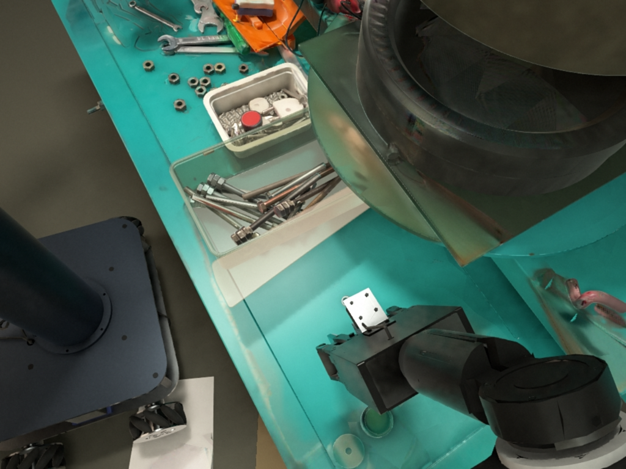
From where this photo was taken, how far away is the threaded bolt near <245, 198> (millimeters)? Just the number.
697

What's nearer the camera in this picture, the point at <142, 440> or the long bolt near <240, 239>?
long bolt near <240, 239>

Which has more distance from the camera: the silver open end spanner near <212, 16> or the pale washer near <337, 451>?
silver open end spanner

